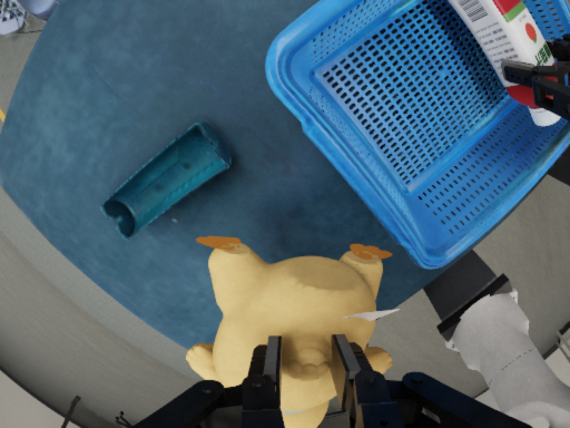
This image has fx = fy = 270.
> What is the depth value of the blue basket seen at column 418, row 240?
236 millimetres
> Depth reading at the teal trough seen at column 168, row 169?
310 millimetres
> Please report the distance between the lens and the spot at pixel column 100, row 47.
239 millimetres
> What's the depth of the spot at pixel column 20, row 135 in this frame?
277 millimetres
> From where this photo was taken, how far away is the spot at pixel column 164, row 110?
281 millimetres
